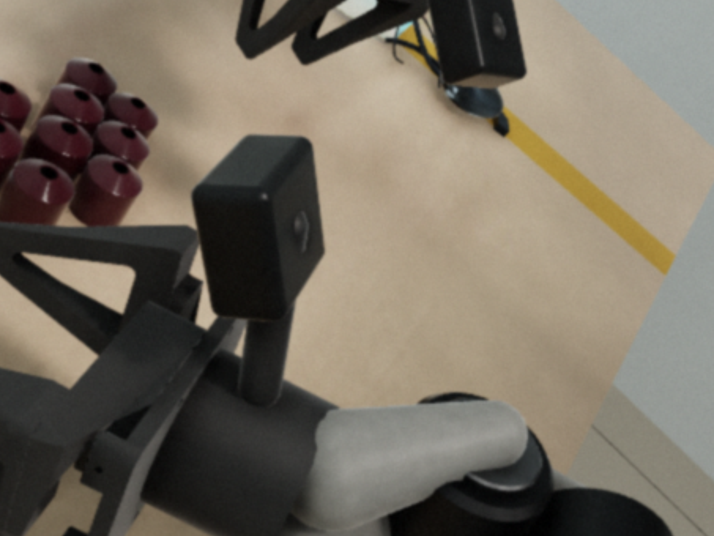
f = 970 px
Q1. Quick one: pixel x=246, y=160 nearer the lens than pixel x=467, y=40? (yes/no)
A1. yes

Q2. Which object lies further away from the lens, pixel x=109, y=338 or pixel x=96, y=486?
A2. Pixel x=109, y=338, it's more distant.

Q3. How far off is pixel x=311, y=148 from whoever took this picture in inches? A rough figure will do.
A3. Around 11 in.

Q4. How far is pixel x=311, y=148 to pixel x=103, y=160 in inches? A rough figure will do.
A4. 10 in or so.

